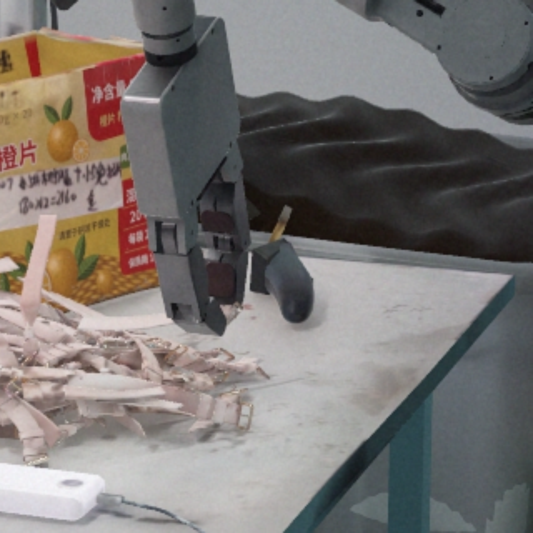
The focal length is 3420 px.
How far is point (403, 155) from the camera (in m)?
4.853
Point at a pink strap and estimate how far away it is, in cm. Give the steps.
Position in the image: (210, 410)
Edge pixels: (75, 373), (252, 418)
Span in pixels = √((252 - 75)² + (418 - 373)²) = 183 px
Physical span ≈ 17.7 cm
Depth = focal length × physical span / span in pixels = 3420 × 17.7 / 183 = 330.8 cm
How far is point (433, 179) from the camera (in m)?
4.774
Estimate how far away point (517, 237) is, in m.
4.489
